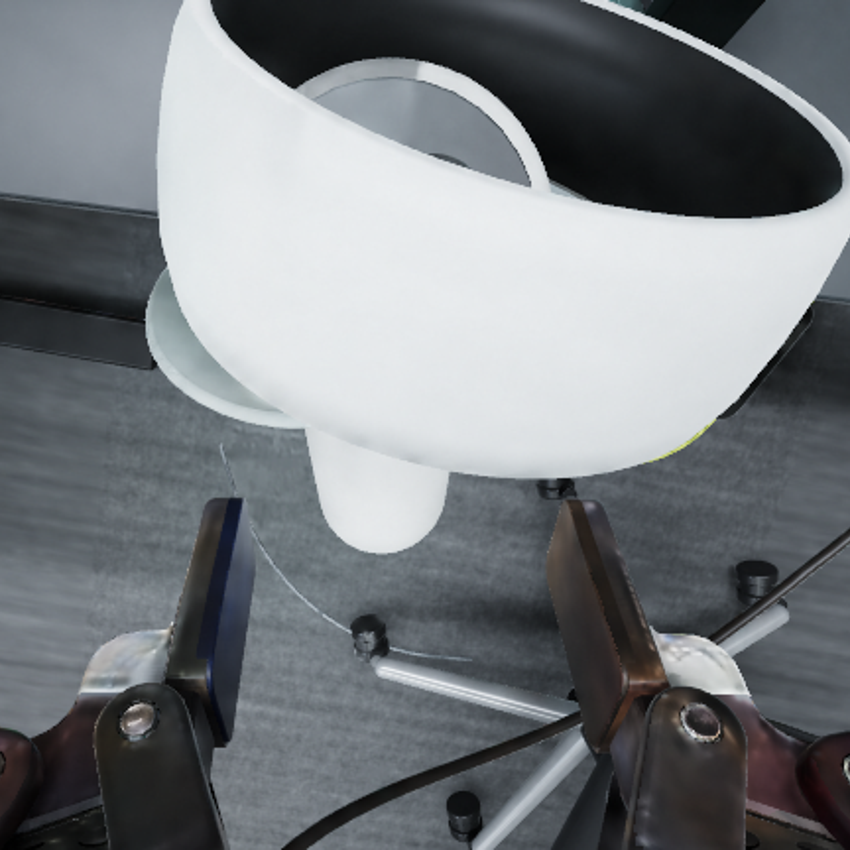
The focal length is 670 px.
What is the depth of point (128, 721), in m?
0.09
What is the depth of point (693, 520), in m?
1.01
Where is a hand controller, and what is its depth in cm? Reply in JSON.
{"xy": [703, 195], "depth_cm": 10.9}
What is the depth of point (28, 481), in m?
0.98
